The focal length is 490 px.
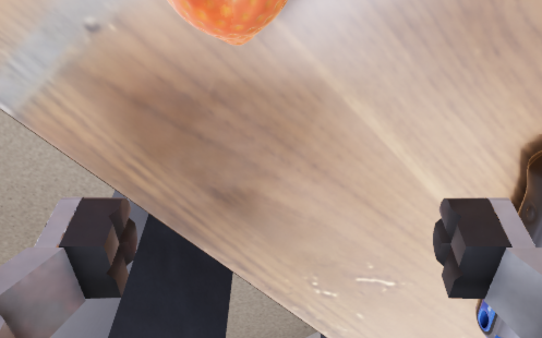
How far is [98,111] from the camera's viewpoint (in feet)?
0.662

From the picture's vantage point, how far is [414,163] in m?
0.214

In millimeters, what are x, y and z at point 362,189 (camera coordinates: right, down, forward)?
(42, 9, 224)

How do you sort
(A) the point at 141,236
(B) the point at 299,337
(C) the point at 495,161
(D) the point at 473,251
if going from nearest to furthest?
(D) the point at 473,251, (C) the point at 495,161, (A) the point at 141,236, (B) the point at 299,337

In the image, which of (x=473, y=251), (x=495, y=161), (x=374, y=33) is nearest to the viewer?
(x=473, y=251)

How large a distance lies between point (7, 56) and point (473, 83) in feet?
0.591

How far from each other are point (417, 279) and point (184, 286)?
14.29 inches

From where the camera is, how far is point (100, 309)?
0.514 m

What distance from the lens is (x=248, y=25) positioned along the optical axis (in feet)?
0.460

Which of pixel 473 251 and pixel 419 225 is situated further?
pixel 419 225

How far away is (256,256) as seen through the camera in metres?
0.254

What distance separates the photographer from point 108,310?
0.498m

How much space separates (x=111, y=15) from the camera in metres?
0.176

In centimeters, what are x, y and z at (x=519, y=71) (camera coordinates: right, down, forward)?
(9.6, -3.8, 18.5)

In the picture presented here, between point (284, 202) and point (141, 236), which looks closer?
point (284, 202)

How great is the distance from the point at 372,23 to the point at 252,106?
2.24 inches

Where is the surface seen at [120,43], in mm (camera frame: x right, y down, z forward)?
(-56, -47, 183)

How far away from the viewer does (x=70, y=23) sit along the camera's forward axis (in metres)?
0.179

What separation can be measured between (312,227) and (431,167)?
0.209ft

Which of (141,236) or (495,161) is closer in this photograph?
(495,161)

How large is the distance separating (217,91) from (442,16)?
0.291 ft

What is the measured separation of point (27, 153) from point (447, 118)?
132.2cm

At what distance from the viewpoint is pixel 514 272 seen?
0.099 metres
